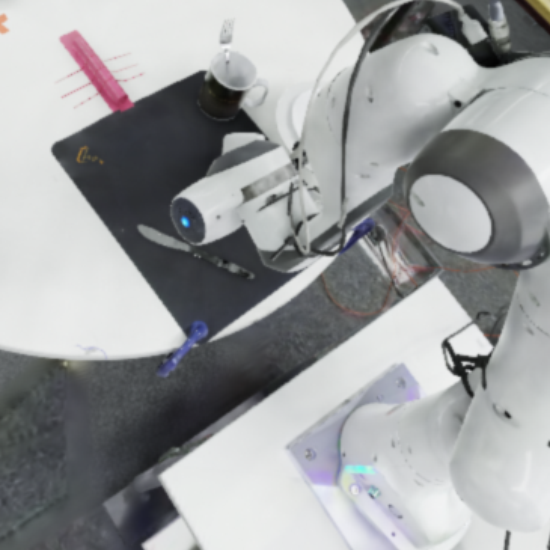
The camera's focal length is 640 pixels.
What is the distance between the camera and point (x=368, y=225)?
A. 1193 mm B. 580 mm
A. 1193 mm
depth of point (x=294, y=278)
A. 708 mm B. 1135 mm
B. 1135 mm
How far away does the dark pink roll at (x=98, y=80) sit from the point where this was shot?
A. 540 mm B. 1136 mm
B. 1136 mm
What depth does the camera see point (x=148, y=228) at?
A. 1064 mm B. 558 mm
A. 1064 mm
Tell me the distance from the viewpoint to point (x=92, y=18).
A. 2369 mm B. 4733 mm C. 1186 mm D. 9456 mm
C. 1186 mm
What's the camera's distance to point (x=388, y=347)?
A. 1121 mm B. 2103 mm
A. 1121 mm
